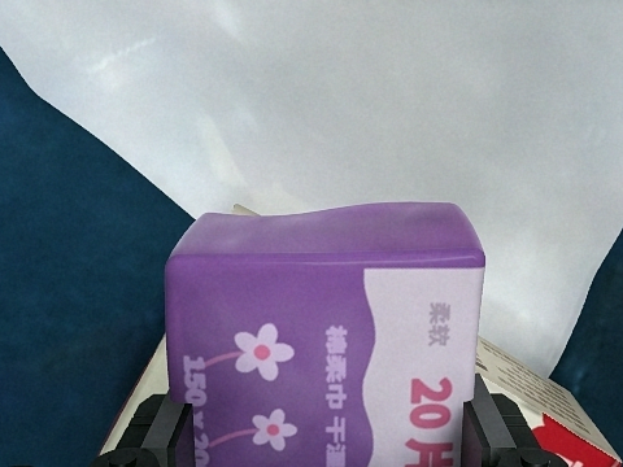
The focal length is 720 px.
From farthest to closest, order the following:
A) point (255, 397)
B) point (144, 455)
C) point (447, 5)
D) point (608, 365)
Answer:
point (608, 365) → point (447, 5) → point (255, 397) → point (144, 455)

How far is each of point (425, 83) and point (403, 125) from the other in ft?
0.051

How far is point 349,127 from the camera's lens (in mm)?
246

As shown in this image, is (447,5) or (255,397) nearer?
(255,397)

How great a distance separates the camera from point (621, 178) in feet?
0.826

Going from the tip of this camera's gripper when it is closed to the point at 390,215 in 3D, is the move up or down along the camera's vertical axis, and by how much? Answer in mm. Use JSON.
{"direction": "up", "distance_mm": 48}

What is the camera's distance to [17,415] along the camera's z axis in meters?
0.280

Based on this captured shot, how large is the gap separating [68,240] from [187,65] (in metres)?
0.078

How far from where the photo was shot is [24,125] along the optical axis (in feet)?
0.827

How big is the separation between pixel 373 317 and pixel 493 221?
12.0cm

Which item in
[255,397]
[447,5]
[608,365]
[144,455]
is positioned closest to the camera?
[144,455]

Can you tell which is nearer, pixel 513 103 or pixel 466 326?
pixel 466 326

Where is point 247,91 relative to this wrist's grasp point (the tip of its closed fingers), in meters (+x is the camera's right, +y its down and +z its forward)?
(-0.026, -0.092, 0.074)

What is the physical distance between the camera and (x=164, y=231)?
26.1cm

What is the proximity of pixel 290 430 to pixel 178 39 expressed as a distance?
5.70 inches

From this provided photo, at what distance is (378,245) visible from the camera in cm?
15.1

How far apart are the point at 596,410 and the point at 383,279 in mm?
173

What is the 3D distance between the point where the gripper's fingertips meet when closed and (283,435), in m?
0.020

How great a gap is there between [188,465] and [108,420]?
14.3cm

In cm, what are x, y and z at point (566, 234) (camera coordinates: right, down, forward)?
(9.2, 0.0, 25.6)

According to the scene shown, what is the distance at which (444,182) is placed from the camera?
25.0 cm

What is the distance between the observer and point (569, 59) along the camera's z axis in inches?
9.48

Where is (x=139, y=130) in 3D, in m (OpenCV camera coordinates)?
(-0.060, -0.036, 0.250)

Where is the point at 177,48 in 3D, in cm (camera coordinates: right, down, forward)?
(-4.5, -6.3, 24.3)

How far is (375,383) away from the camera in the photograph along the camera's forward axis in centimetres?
15.2

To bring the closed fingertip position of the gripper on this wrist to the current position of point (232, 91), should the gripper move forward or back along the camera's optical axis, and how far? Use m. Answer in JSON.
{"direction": "forward", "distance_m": 0.074}

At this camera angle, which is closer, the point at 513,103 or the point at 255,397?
the point at 255,397
